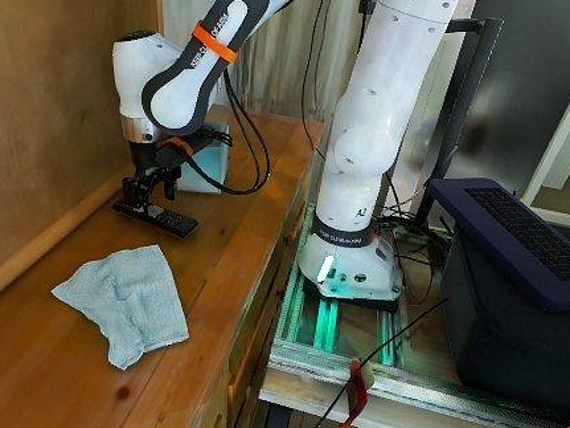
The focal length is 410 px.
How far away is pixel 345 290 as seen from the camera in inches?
33.61

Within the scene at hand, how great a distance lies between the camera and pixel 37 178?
2.225ft

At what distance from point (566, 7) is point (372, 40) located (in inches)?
56.06

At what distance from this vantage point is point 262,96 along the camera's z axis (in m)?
1.876

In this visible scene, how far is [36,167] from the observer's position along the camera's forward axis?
0.669 m

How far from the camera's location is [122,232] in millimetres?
821

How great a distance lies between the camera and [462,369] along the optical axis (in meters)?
0.773

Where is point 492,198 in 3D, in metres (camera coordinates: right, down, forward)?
(0.443, -0.038, 0.923)

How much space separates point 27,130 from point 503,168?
1.953 metres

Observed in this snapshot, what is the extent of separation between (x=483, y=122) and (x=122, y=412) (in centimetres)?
185.1

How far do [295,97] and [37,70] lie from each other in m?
1.371

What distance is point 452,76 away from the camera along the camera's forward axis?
179.6cm

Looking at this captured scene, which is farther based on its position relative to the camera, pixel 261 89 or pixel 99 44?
pixel 261 89

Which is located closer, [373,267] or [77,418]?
[77,418]

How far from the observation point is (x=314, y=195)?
2110 mm

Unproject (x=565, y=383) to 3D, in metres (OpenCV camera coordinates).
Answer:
(0.434, 0.263, 0.690)
